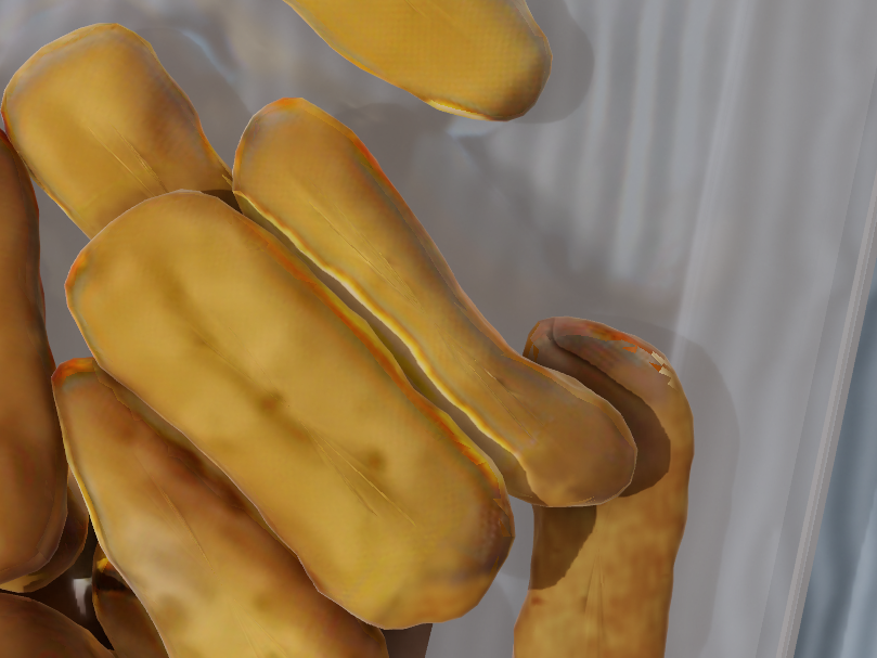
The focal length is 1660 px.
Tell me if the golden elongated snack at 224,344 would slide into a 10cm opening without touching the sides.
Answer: yes
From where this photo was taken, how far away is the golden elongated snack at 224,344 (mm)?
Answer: 373mm
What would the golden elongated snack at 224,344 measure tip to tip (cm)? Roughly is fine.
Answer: 12cm
